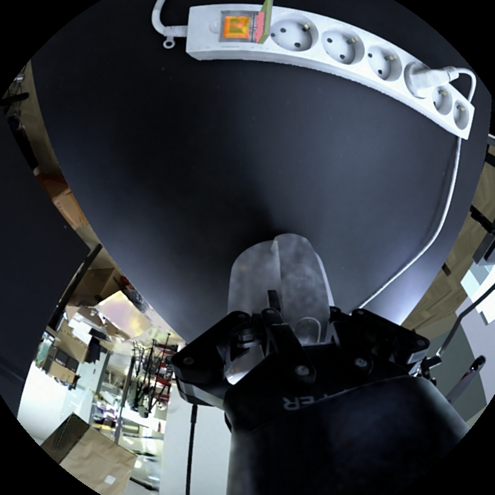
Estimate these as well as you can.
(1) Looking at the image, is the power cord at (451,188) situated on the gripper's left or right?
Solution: My answer: right.
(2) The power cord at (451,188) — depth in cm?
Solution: About 17.2cm from the camera.
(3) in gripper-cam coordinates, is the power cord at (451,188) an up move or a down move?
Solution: Looks like up.
